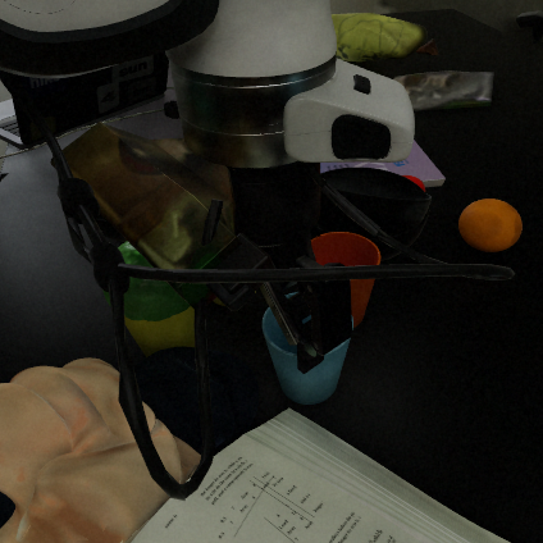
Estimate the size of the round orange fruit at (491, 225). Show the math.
Actual size ≈ 7.5 cm
Opposite edges: (458, 225), (522, 225)
Size in pixels = 522 − 458 = 64 px
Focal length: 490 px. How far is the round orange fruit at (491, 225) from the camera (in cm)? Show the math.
Distance from the camera = focal length × actual size / size in pixels = 490 × 7.5 / 64 = 57.4 cm
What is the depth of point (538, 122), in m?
0.929
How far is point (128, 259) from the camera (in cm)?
40.7
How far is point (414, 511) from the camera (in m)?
0.360
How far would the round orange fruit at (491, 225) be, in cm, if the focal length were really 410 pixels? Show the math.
Distance from the camera = focal length × actual size / size in pixels = 410 × 7.5 / 64 = 48.0 cm
